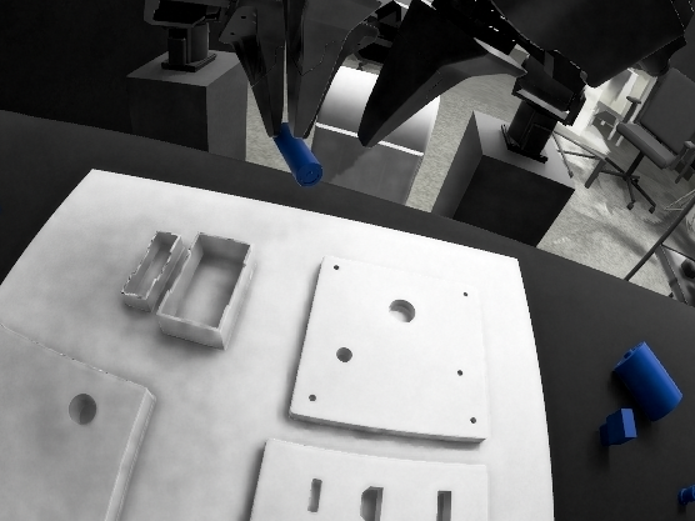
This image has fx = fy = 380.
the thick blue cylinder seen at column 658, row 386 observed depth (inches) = 7.9
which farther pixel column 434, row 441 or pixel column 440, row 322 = pixel column 440, row 322
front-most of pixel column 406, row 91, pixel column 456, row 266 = pixel column 406, row 91
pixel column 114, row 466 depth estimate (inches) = 5.2
